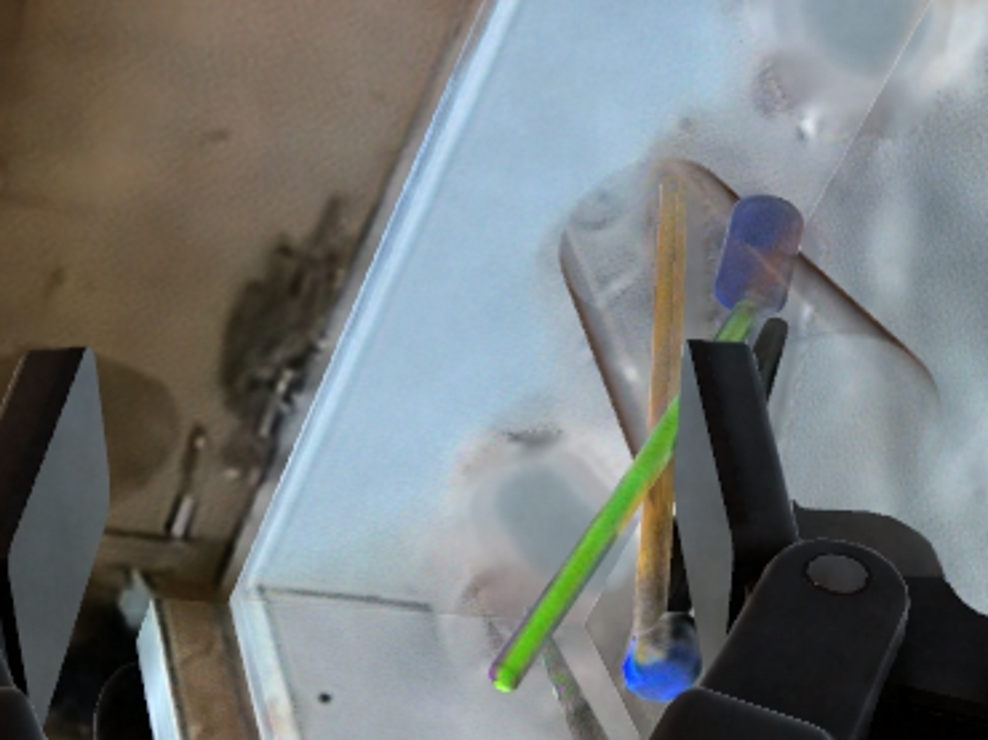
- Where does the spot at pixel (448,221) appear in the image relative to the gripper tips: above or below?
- Above.
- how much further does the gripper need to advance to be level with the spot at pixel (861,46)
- 24.8 centimetres.
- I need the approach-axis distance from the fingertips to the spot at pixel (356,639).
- 21.5 centimetres.
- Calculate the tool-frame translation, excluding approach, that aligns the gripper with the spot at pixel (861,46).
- 10.9 centimetres right, 5.5 centimetres down.
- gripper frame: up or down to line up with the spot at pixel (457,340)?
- Down.
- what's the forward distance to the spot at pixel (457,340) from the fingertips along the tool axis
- 22.7 centimetres.
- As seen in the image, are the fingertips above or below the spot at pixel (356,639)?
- Above.
